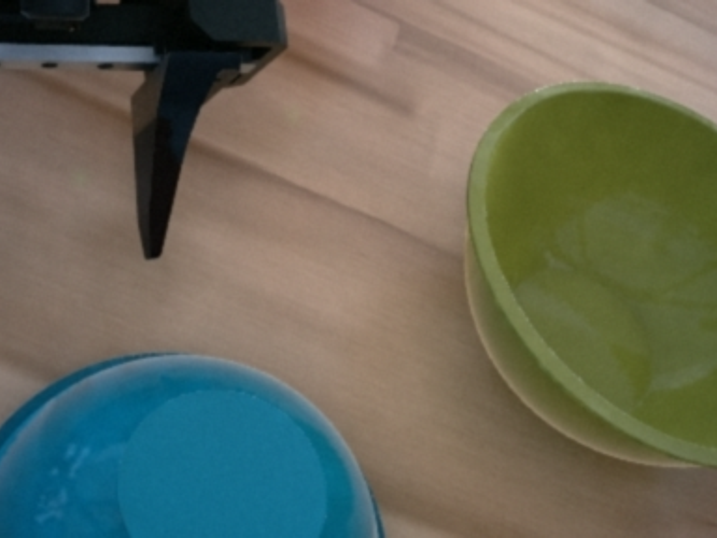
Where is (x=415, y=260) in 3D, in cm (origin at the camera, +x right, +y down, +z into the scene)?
(2.7, -0.4, 48.6)

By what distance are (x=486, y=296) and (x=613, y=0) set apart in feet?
1.075

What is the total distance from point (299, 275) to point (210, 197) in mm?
53

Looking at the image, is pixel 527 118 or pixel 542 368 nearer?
pixel 542 368

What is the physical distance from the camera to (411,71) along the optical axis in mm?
554

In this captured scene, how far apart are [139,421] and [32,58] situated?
0.449 ft

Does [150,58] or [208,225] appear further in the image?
[208,225]

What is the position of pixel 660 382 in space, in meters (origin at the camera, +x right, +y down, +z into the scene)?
(0.142, 0.053, 0.490)

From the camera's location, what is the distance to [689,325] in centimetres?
50.2

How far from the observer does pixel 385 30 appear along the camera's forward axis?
1.850 ft

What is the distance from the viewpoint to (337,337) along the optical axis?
1.470 ft

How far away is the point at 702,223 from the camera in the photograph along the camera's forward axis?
504 millimetres

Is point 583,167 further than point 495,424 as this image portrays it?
Yes

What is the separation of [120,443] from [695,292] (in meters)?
0.303

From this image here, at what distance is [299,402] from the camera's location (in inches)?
14.39

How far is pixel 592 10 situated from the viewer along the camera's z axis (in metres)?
0.641

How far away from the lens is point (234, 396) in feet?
1.122
